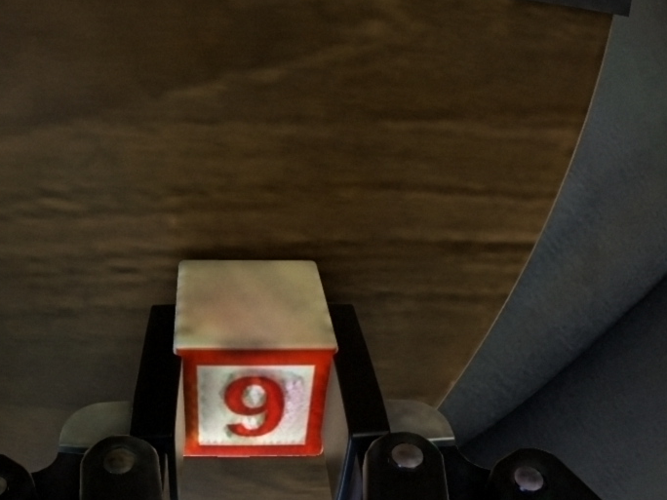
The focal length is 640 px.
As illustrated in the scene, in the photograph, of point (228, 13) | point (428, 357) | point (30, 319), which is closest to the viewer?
point (228, 13)

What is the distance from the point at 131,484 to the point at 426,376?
98 mm

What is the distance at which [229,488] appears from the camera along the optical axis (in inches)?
6.91

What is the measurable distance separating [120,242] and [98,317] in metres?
0.021

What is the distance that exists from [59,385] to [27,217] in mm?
48

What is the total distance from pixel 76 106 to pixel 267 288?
0.052 metres

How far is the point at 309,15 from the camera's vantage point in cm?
11.3

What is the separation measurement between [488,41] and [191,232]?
7.2cm

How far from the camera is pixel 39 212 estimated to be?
123 mm

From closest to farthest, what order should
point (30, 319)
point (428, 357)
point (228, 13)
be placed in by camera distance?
1. point (228, 13)
2. point (30, 319)
3. point (428, 357)

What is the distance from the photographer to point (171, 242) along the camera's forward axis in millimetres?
132

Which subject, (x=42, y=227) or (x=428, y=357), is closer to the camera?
(x=42, y=227)

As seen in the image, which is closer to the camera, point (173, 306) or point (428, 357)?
point (173, 306)

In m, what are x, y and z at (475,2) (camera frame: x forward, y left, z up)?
(0.116, -0.029, 0.047)

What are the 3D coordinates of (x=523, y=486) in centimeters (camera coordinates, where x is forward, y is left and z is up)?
(8.8, -2.9, -3.4)

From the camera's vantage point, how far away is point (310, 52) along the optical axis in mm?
116

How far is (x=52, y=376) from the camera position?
5.72 inches

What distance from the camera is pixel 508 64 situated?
0.405 ft

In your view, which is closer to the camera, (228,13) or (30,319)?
(228,13)

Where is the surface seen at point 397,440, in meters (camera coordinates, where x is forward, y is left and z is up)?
(0.094, -0.010, -0.028)

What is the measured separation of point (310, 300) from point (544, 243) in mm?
881

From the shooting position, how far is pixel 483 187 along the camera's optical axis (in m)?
0.137

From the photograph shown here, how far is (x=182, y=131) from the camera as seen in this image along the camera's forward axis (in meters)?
0.120
